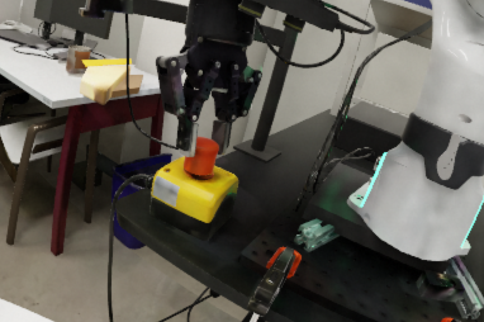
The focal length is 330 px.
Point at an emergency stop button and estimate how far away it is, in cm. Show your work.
Position in the image: (207, 151)
Edges: (196, 174), (205, 138)
Size in pixels = √((205 − 196)² + (174 − 138)²) = 37 px
Real size ≈ 4.1 cm
Distance = focal length × real size ÷ size in pixels = 330 × 4.1 ÷ 37 = 36.6 cm
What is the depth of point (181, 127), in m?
0.335
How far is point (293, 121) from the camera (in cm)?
208.7
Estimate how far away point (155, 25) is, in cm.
163.2
